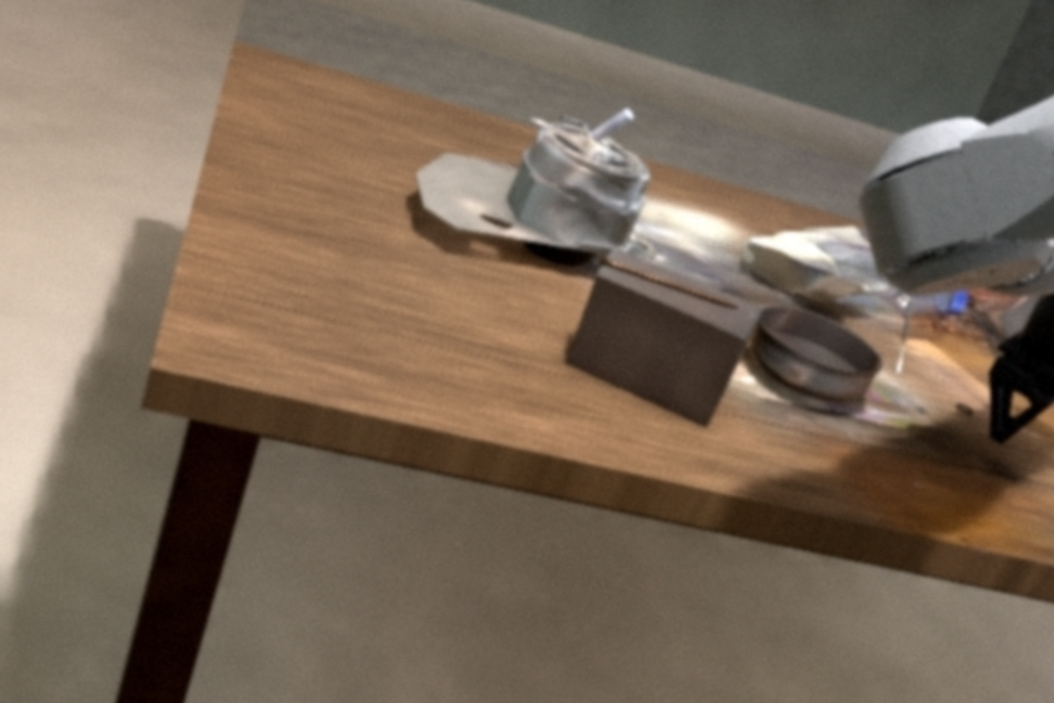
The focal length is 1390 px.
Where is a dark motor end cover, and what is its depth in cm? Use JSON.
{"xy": [786, 351], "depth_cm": 130.9}
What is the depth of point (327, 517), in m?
2.25
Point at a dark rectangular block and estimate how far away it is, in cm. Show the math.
Pixel: (631, 313)
Edges: (586, 302), (736, 369)
Apparent size = √((736 - 586)² + (369 - 302)²) = 164 px
True size ≈ 14.1 cm
Depth = focal length × true size / apparent size = 1390 × 14.1 / 164 = 119.5 cm
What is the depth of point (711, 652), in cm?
227.8
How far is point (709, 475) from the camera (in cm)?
113.8
